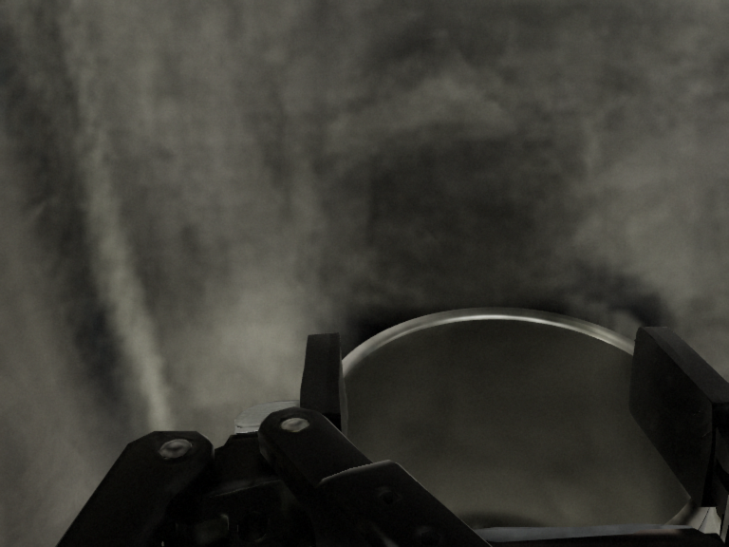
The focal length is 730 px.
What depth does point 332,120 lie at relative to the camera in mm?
181

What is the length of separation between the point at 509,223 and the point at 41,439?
134 mm

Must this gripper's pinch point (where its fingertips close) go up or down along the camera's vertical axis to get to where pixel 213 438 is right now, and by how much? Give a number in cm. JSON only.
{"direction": "down", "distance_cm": 3.2}

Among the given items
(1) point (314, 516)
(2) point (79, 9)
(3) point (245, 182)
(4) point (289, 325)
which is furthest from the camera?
(4) point (289, 325)

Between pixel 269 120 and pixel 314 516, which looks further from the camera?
pixel 269 120

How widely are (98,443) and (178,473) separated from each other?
0.382 ft

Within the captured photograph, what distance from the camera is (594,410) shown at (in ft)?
0.669

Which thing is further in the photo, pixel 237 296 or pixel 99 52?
pixel 237 296

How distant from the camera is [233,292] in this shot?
203 mm

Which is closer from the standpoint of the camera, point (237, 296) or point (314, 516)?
point (314, 516)

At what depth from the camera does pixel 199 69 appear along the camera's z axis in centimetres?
17.4

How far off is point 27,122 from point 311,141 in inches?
2.65

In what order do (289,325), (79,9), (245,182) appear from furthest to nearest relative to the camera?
(289,325) > (245,182) > (79,9)

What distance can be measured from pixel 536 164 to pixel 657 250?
45 mm

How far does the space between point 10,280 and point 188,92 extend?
62mm

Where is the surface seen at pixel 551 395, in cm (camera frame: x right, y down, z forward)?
(5.4, 3.6, 21.1)

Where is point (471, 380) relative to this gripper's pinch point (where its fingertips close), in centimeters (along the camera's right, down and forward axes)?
(0.4, 1.2, 4.4)

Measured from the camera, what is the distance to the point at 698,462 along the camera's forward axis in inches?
5.33

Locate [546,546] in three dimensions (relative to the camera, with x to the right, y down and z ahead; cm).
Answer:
(2.4, 3.6, 9.5)

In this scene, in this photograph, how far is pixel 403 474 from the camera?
0.319ft

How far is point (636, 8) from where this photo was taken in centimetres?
17.0

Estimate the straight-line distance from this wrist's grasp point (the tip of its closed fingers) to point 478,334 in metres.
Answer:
0.037

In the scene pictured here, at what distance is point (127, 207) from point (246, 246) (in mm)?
32

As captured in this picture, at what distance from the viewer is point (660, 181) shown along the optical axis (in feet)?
0.629

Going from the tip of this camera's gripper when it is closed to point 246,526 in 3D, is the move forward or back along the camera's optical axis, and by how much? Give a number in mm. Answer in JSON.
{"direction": "back", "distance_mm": 56}

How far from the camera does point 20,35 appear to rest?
0.164m

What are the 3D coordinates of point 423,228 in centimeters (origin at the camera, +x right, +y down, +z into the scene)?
(1.6, -1.2, 19.6)
